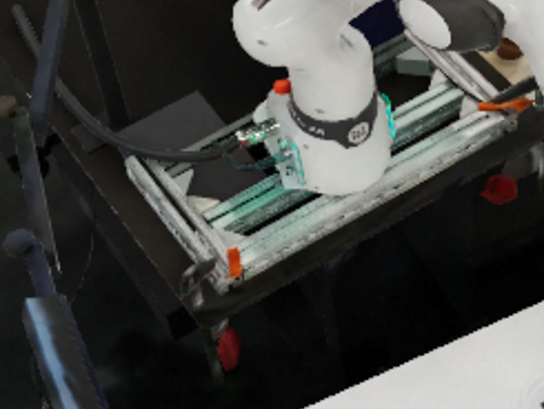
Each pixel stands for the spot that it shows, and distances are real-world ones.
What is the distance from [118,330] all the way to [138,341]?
0.179 ft

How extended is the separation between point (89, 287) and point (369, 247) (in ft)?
3.622

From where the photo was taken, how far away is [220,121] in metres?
2.192

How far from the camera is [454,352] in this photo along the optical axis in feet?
6.872

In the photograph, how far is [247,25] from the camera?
70.43 inches

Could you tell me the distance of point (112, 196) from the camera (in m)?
2.168

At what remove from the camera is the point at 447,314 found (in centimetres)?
305.6

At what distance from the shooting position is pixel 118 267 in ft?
10.583

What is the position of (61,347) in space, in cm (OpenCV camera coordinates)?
(-19.7, 13.4, 137.5)

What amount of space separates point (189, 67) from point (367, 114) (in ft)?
1.396

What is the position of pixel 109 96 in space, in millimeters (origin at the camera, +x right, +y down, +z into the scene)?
(-240, -160, 2185)

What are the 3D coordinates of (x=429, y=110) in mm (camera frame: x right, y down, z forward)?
(229, -137, 2157)

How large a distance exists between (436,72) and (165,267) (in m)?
0.503

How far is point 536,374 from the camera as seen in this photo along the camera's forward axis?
6.752 feet

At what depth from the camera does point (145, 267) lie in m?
2.755

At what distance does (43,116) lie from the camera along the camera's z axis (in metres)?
1.780
